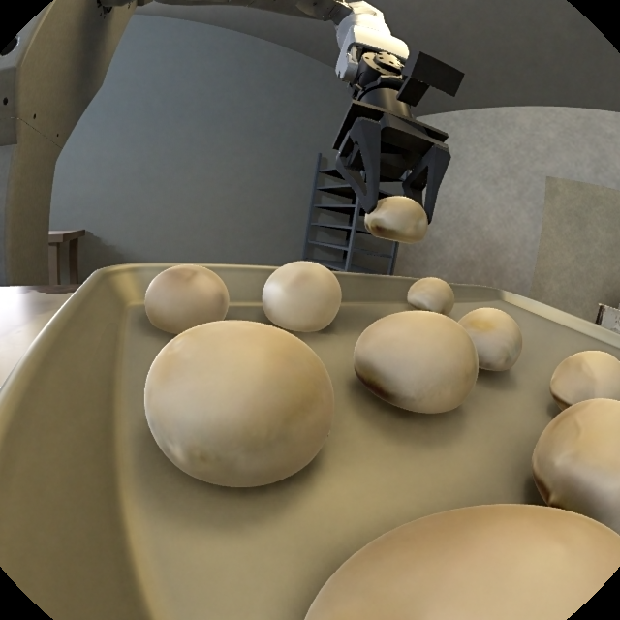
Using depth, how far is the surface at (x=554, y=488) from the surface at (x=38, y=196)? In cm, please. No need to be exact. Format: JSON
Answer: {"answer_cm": 54}
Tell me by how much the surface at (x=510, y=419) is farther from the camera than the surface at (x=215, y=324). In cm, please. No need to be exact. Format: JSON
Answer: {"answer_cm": 3}
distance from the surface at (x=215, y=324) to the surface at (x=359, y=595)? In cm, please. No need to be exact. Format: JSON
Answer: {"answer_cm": 7}
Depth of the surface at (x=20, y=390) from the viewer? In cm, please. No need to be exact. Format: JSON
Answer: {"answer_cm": 3}
